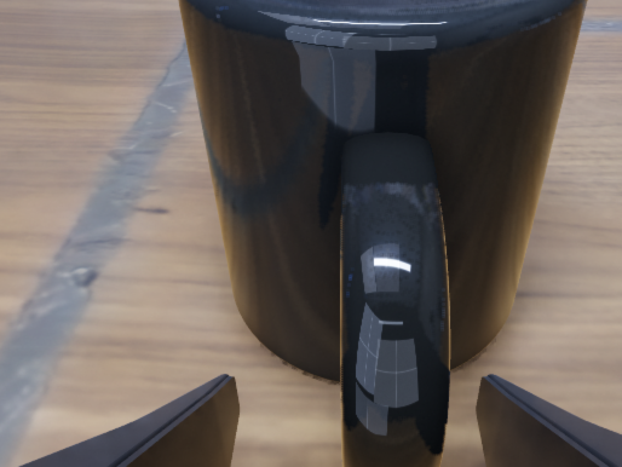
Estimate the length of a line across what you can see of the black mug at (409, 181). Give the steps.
True size ≈ 8.0 cm
Endpoints: (203, 131), (535, 212)
Apparent size = √((535 − 203)² + (212 − 131)²) = 342 px
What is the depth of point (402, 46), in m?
0.100
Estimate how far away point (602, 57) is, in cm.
31.4
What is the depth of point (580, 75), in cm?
29.9
